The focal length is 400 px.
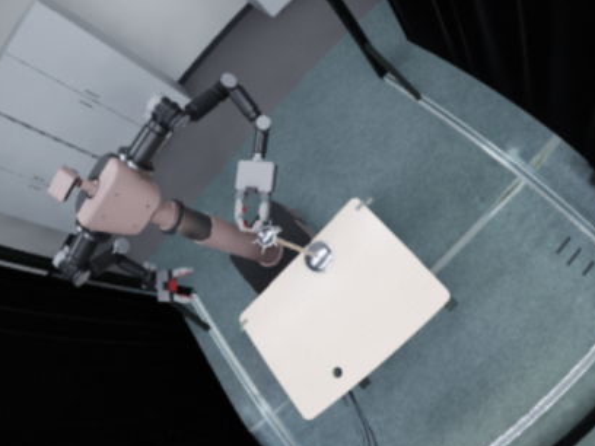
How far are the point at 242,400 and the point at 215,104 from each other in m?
1.956

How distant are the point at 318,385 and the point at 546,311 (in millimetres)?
1213

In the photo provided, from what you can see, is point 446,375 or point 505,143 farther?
point 505,143

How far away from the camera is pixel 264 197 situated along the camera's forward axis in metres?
1.450

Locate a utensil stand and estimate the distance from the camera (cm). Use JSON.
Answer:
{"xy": [320, 261], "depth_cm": 167.5}

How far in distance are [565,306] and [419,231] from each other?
3.048ft

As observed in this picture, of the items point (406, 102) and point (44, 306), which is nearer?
point (44, 306)

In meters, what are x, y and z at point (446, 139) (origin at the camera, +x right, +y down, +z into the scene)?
(0.898, -0.506, 2.227)

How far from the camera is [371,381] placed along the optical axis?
2100 mm

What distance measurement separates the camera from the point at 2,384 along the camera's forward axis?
136.3 cm

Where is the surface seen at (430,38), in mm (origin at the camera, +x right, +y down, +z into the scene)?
(837, -1171, 2218)

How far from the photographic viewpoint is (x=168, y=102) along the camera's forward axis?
4.482ft

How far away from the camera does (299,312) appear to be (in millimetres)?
1686

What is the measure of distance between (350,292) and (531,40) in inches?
52.50

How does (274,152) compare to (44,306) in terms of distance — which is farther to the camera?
(274,152)

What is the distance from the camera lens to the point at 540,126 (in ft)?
6.350

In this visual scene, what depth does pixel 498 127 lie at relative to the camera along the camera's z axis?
6.800 feet

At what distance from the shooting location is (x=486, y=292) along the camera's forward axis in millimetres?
1903
